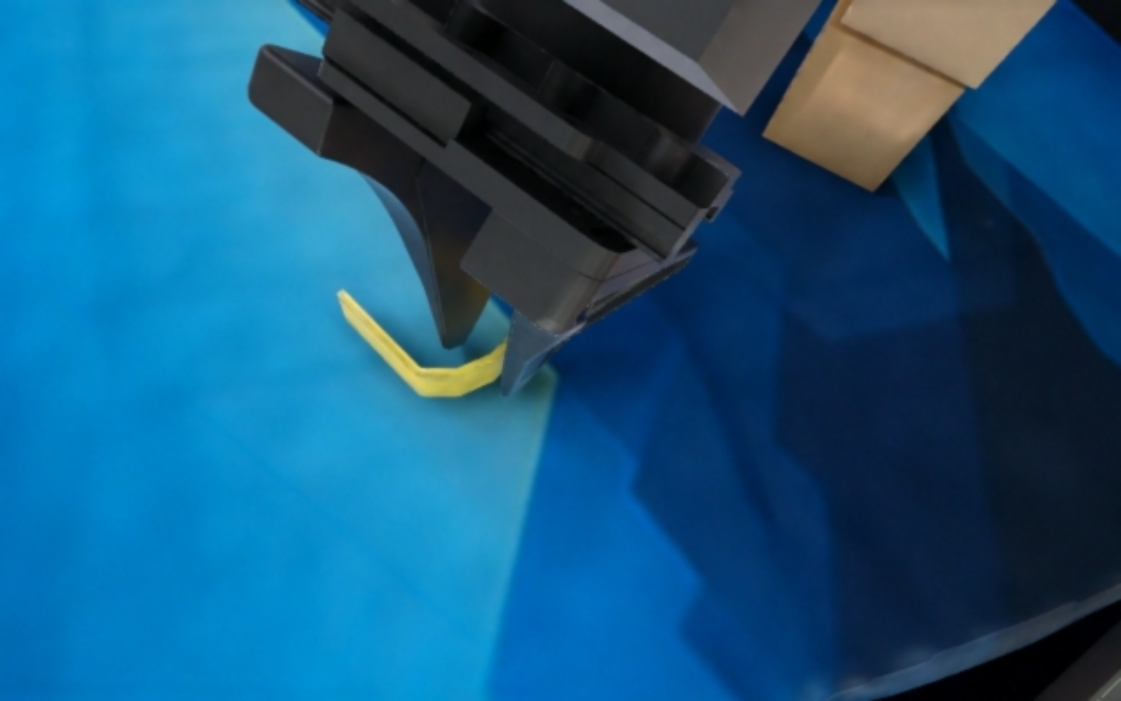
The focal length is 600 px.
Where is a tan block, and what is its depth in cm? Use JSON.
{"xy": [841, 102], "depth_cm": 26.2}
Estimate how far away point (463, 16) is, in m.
0.096
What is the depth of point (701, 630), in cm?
18.8
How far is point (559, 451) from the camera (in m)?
0.209
